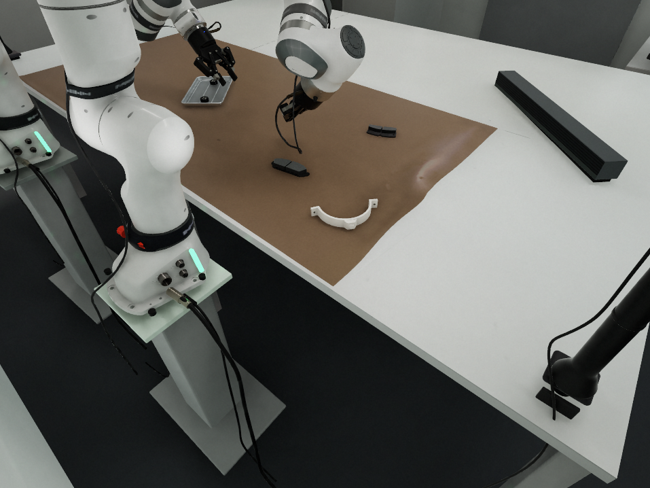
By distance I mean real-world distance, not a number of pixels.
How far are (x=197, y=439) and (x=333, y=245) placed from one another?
2.758ft

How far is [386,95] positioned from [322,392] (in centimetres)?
106.9

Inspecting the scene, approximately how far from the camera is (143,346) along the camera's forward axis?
4.765ft

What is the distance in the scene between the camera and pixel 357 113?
1265mm

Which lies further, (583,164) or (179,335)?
(583,164)

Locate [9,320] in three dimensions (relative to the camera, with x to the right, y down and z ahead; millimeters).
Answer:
(-1282, 310, 1548)

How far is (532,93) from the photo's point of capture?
1236 mm

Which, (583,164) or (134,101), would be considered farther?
(583,164)

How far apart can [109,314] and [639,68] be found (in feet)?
7.958

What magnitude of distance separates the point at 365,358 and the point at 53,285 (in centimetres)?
139.0

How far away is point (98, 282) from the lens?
140.2 cm

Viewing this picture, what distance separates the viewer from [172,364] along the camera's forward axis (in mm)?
1028

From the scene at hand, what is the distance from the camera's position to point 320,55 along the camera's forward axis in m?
0.780

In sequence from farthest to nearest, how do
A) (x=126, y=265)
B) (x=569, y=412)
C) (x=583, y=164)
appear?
1. (x=583, y=164)
2. (x=126, y=265)
3. (x=569, y=412)

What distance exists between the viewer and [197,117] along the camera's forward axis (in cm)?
125.0

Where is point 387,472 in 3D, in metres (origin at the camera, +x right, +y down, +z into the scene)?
(0.188, 0.685, 1.165)

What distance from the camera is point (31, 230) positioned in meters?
1.944

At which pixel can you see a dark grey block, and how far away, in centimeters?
[291, 166], 101.3 centimeters
